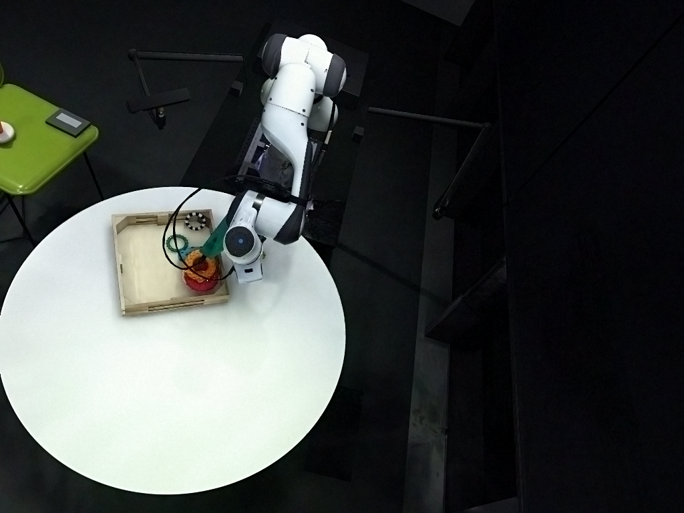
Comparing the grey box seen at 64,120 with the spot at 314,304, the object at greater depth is the grey box seen at 64,120.
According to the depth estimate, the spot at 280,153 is 1.67 m from the camera.
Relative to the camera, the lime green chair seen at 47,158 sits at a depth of 1.84 m.
